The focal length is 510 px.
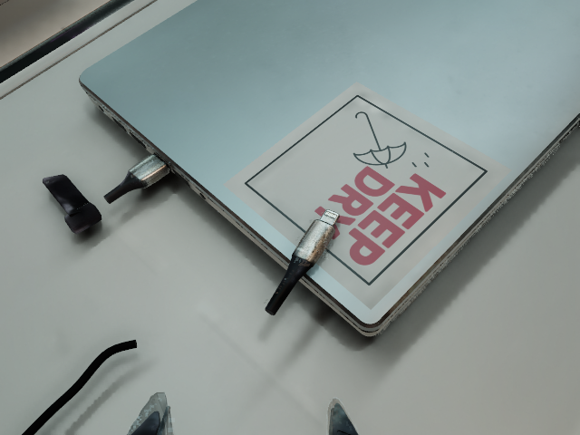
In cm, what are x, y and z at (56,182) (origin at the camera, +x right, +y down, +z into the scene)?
(-12.4, -1.8, 26.9)

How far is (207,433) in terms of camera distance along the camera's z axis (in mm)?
193

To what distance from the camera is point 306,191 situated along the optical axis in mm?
225

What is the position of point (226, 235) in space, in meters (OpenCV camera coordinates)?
(-0.031, 0.009, 0.244)

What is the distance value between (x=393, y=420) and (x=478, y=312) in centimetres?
5.6

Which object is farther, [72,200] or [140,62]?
[140,62]

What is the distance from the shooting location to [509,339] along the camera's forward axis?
0.199 meters

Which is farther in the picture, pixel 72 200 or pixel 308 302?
pixel 72 200

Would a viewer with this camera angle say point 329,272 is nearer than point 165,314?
Yes

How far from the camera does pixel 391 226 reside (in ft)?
0.688

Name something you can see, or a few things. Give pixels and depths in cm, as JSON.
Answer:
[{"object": "black cable", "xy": [46, 413], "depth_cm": 19.0}, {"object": "charging plug", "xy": [311, 243], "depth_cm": 20.3}]

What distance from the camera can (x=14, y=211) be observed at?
0.270 meters

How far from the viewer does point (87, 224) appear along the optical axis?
245 millimetres

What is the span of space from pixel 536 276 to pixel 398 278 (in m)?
0.063

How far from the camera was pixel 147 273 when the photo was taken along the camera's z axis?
237mm

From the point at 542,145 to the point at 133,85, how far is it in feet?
0.692

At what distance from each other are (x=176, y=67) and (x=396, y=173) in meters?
0.143

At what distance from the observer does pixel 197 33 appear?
0.304 m
